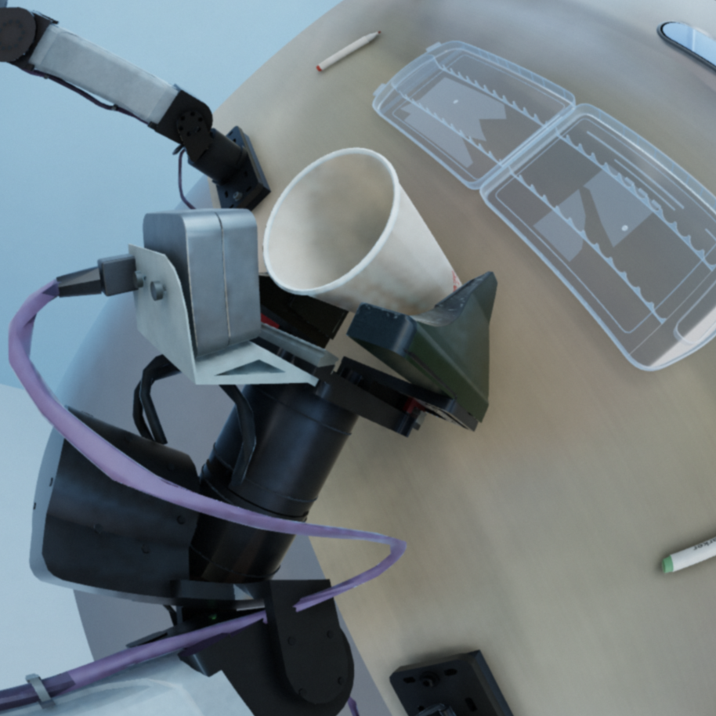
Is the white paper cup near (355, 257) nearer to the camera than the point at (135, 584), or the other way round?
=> The point at (135, 584).
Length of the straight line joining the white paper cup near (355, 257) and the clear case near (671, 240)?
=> 9.2 inches.
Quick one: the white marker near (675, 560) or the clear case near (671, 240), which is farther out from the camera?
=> The clear case.
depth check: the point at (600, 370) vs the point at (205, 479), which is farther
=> The point at (600, 370).
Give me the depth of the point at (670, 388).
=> 7.5 inches.
